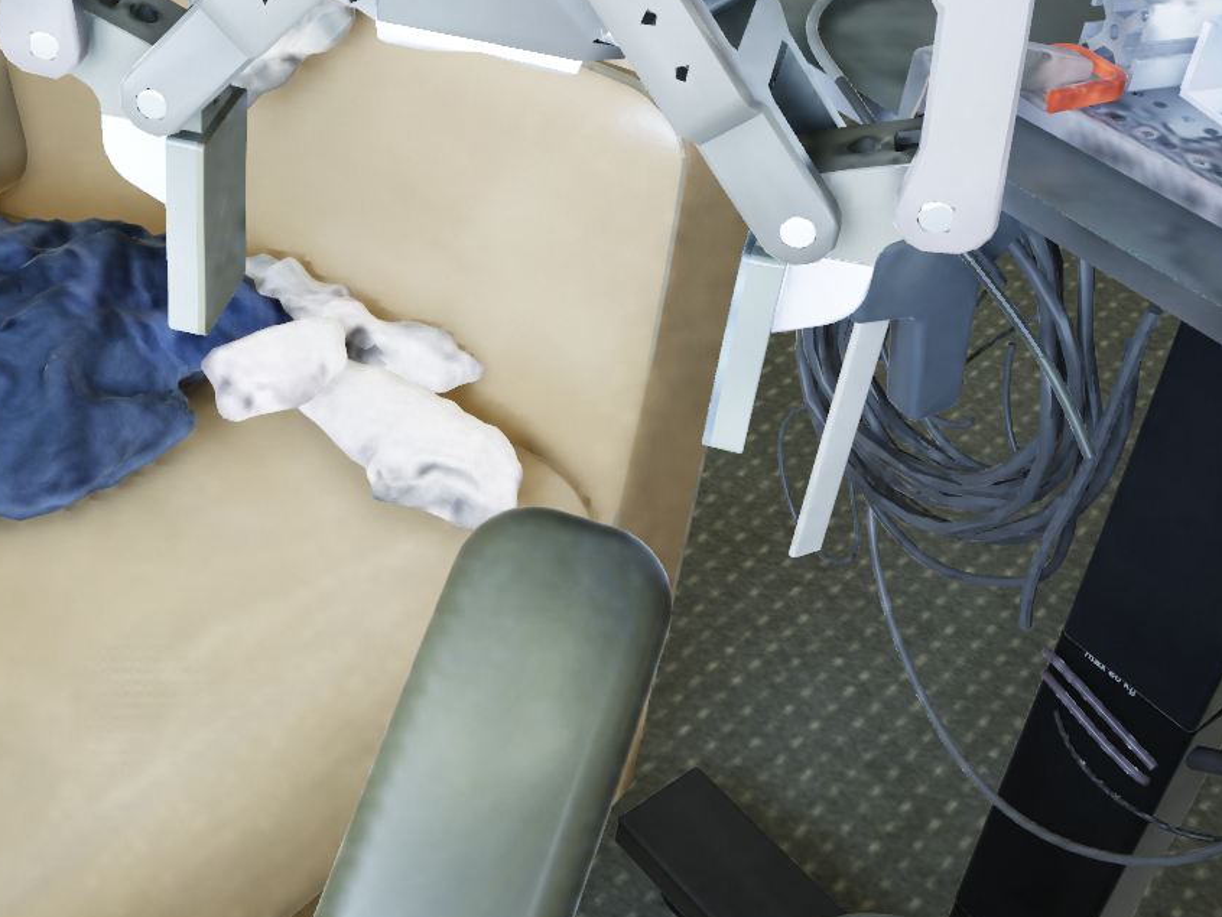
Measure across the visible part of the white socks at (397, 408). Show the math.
Physical size ~ 16.8 cm
Endpoints: (245, 336), (521, 468)
Size in pixels = sqrt((521 - 245)**2 + (468 - 336)**2) = 306 px
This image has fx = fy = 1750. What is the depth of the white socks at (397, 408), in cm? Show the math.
Depth = focal length * physical size / size in pixels = 1750 * 16.8 / 306 = 96.1 cm
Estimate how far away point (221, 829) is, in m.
0.84
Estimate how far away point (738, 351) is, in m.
0.27
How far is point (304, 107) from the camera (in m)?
1.03
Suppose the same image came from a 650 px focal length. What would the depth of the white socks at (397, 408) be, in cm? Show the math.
Depth = focal length * physical size / size in pixels = 650 * 16.8 / 306 = 35.7 cm
